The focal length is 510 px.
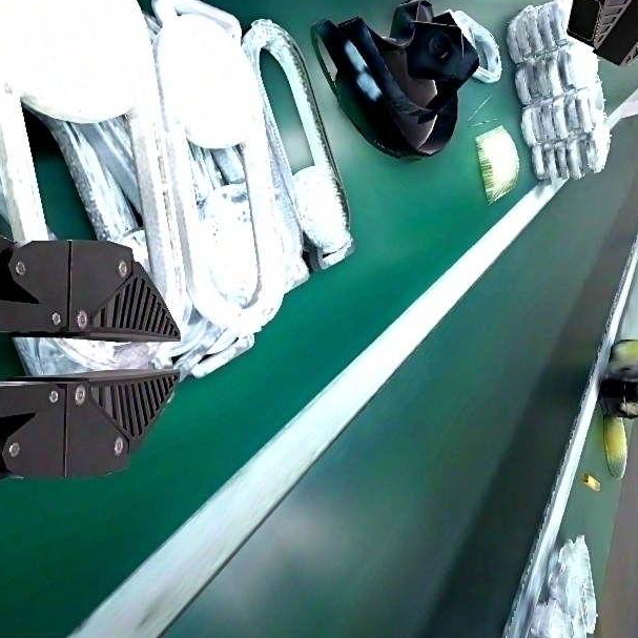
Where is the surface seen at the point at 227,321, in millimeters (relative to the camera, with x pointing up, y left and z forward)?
(-1, 46, 254)

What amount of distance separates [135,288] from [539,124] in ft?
2.63

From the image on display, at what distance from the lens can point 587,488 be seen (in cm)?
100.9

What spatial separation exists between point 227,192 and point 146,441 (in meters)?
0.15

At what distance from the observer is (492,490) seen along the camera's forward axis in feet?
2.08

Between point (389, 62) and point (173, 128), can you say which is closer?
point (173, 128)

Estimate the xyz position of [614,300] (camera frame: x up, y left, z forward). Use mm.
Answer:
(52, -809, 1395)

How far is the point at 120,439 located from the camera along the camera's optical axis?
0.16m

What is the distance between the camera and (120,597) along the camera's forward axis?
249mm

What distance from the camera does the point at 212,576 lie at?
293 mm

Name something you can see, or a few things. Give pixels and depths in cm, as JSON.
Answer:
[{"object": "stacked white clips", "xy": [539, 147], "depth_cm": 84.0}, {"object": "black strap gear", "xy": [376, 71], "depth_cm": 43.7}]

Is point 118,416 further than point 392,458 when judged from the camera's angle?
No

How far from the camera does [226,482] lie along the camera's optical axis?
1.006ft

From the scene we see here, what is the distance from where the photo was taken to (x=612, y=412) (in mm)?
1154

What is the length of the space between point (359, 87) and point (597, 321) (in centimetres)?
101.2

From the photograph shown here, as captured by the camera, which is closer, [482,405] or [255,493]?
[255,493]

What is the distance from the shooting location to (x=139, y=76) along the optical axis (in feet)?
0.69

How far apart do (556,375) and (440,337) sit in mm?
457
